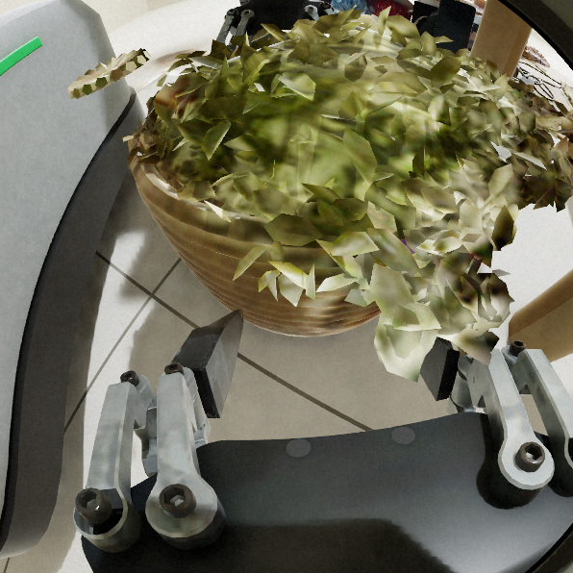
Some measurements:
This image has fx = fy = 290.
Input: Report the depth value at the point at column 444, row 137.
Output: Approximately 7.2 cm.
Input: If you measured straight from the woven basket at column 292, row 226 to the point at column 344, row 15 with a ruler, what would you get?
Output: Approximately 8.7 cm.
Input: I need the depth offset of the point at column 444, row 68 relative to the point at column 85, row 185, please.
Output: Approximately -11.2 cm.
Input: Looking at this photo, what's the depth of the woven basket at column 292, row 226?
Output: Approximately 6.8 cm.
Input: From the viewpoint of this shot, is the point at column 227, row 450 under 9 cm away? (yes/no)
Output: Yes.
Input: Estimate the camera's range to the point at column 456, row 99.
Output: Approximately 7.9 cm.
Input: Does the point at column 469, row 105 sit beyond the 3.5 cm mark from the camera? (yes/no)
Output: Yes.
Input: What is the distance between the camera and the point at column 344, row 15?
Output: Approximately 7.0 cm.
